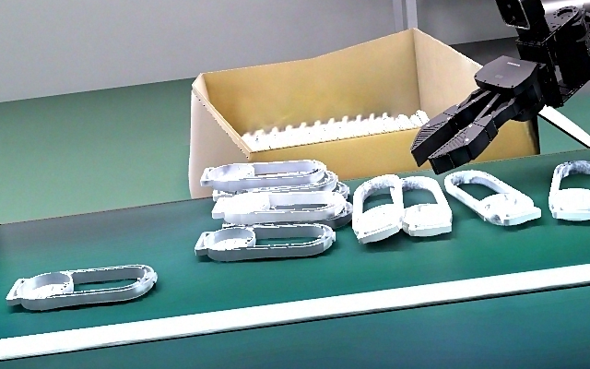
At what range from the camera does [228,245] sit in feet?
3.586

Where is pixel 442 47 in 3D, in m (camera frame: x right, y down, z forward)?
(0.295, -0.274, 1.770)

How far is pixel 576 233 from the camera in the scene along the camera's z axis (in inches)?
40.43

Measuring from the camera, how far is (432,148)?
1121 mm

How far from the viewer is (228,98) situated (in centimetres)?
192.9

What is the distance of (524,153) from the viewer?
4.288 feet

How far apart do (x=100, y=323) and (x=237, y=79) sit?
1.029m

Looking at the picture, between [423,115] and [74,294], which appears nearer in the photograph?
[74,294]

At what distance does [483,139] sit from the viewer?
107.8 centimetres

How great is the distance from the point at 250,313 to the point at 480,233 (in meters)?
0.302

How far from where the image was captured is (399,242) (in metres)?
1.061

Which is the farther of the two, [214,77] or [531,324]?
[214,77]

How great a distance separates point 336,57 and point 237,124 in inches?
10.34

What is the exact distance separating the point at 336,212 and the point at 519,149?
0.353 metres

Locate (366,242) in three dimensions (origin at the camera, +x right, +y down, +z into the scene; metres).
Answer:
(0.084, 0.068, 1.044)

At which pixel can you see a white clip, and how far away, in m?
(373, 223), 1.096 m

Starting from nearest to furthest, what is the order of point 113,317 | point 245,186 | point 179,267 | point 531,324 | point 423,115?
1. point 531,324
2. point 113,317
3. point 179,267
4. point 245,186
5. point 423,115

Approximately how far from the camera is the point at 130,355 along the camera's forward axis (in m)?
0.899
